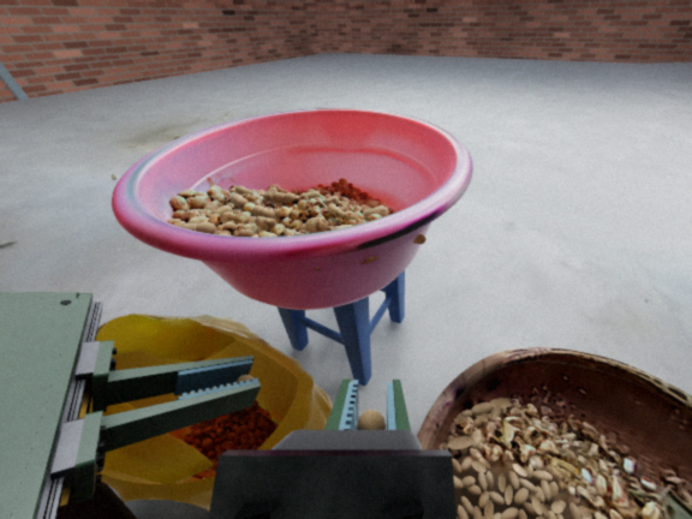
the depth at the blue stool @ <297, 323>? In millimetres, please. Reply in plain English.
Answer: Close to 560 mm.
Range to the pink plastic basin @ <379, 155>? In millimetres, please. Reply in plain English.
Answer: The pink plastic basin @ <379, 155> sits about 483 mm away.
Kindly provide the distance between the spot at pixel <461, 463> and the round brown basket @ <644, 422>. In millimetres, please. Reply in plain English.
Answer: I'd say 315 mm.
the spot at pixel <0, 489> vs the spot at pixel <397, 114>, which is further away
Reply in plain English.
Answer: My answer is the spot at pixel <397, 114>.
Could you work out the distance between the pink plastic basin @ <379, 155> and the blue stool @ <297, 323>? In millimetres, please. Reply in plain English.
Answer: About 363 mm, straight-line.
From where this photo was taken, how far away is the round brown basket @ <644, 422>? In millimetres, please. Reply in plain English.
Answer: 372 mm, roughly.
I'd like the distance from the camera to the spot at pixel <461, 463>. In millimetres, please. Reply in plain English.
Answer: About 389 mm from the camera.
What's the distance to the spot at pixel <200, 476> from the camera position? In millimetres, please. Reply in plain English.
Answer: About 426 mm from the camera.
